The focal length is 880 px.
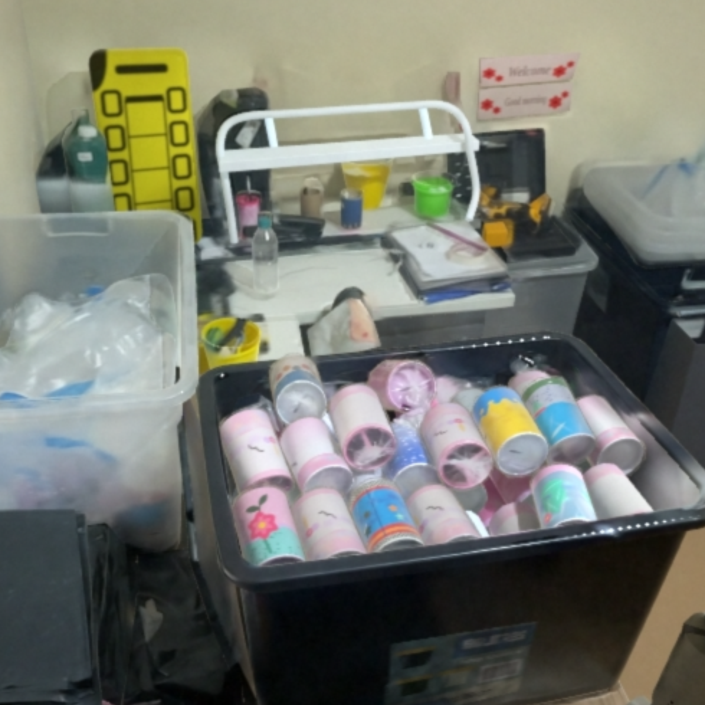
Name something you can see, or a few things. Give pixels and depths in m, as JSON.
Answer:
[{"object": "pink white cylinder", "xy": [261, 455], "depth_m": 1.106}]

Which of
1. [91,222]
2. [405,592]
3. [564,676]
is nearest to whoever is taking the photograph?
[405,592]

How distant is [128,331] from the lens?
142.0 centimetres

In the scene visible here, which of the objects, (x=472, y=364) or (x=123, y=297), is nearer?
(x=472, y=364)

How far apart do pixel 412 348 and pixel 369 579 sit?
45.1cm

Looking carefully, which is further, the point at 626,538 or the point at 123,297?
the point at 123,297

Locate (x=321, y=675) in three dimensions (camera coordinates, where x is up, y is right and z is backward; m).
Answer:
(-0.396, -0.038, -1.075)

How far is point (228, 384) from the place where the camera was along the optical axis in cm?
127.1

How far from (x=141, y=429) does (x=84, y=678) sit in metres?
0.341

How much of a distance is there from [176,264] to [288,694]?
2.872ft

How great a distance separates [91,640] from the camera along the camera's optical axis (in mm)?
1136

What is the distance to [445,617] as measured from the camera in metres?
1.063

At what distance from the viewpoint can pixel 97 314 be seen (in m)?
1.465

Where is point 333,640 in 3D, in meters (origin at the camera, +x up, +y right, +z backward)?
(-0.343, -0.023, -1.043)

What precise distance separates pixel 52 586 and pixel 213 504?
310mm

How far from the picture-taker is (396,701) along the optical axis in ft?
3.734

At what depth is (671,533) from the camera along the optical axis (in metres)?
1.037

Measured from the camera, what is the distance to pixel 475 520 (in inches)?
44.37
